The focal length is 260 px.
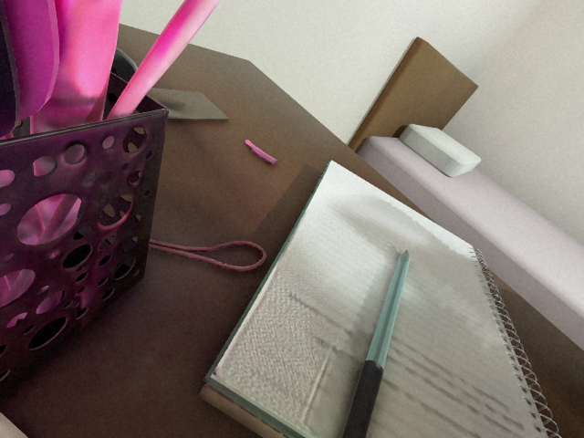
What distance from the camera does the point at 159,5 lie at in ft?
1.970

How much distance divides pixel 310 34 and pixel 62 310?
3.452 ft

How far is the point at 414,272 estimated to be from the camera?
0.764ft

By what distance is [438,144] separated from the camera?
5.309 feet

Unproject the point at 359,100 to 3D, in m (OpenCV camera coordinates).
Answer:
(0.353, -0.614, 1.376)

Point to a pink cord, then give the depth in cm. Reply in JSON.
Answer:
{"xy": [169, 250], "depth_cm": 16.6}

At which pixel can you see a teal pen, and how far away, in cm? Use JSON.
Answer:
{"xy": [378, 356], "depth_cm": 14.2}

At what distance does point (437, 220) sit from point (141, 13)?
1.413 meters

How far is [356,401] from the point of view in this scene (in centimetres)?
12.2

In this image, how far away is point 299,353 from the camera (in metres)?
0.134

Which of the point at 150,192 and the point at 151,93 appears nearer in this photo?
the point at 150,192

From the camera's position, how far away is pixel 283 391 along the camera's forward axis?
0.388 feet

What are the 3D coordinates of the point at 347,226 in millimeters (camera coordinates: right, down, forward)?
(50, 7, 238)

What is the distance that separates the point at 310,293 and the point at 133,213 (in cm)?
10.7

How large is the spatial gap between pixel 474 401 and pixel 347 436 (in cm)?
10.3

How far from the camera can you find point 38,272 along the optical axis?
0.263 ft

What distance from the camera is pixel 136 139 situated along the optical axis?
0.100 metres

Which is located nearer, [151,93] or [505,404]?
[505,404]

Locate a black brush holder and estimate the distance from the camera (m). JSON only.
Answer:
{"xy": [97, 262], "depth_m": 0.103}

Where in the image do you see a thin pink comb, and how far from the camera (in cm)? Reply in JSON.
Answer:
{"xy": [129, 99], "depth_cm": 8.4}

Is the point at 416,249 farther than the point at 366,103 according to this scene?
No
